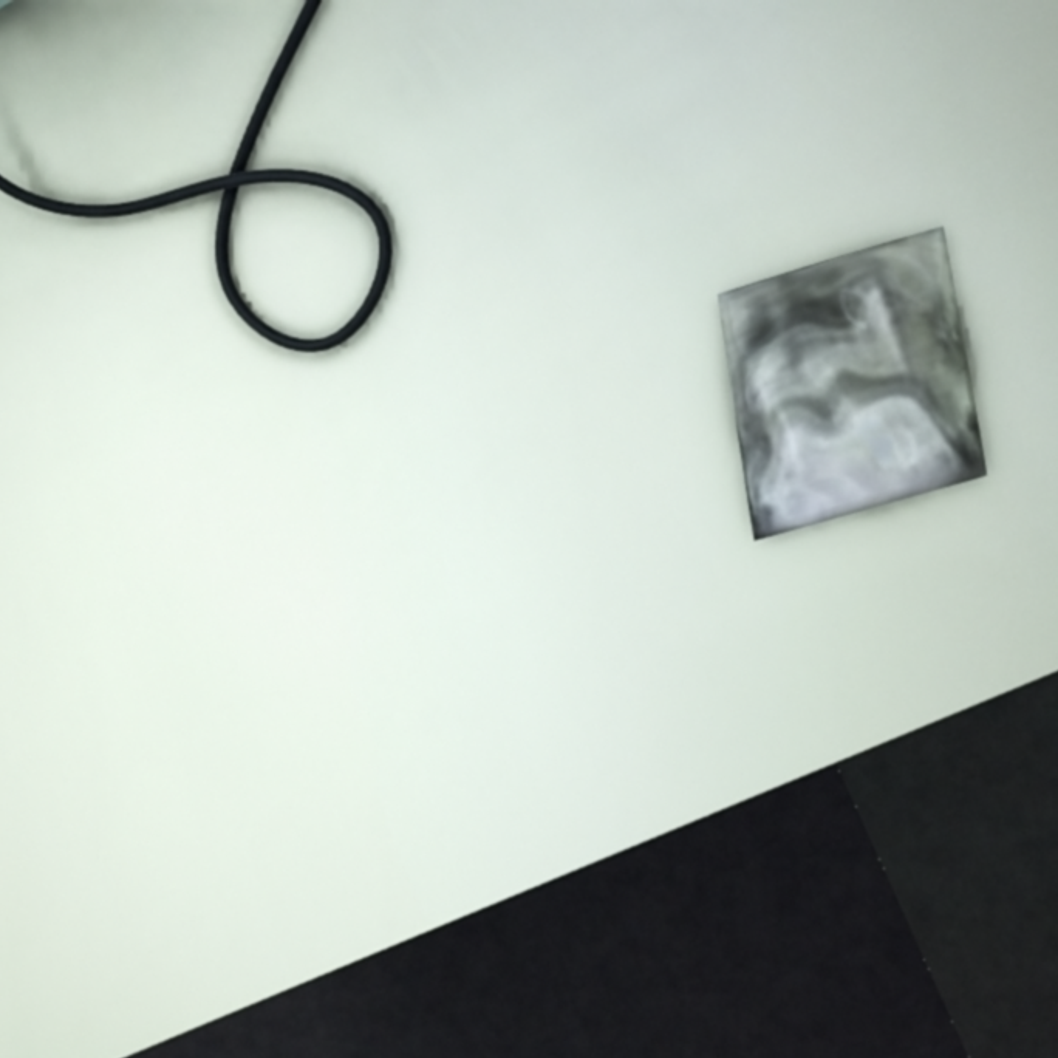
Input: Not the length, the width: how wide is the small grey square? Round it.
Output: approx. 0.12 meters
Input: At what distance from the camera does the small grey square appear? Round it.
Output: approx. 1.01 meters
